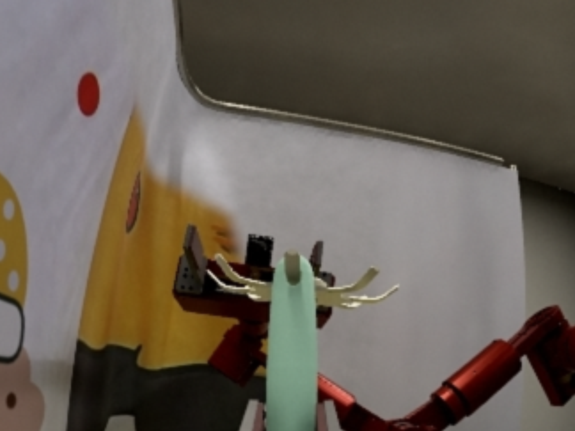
the white utensil rack at (x=320, y=291) left/right from fingers (cm): 1.3 to the right
vertical error from the tool axis to the white utensil rack at (x=320, y=291), wrist view (cm): 3.9 up
depth of the white utensil rack at (x=320, y=291) (cm): 20.0
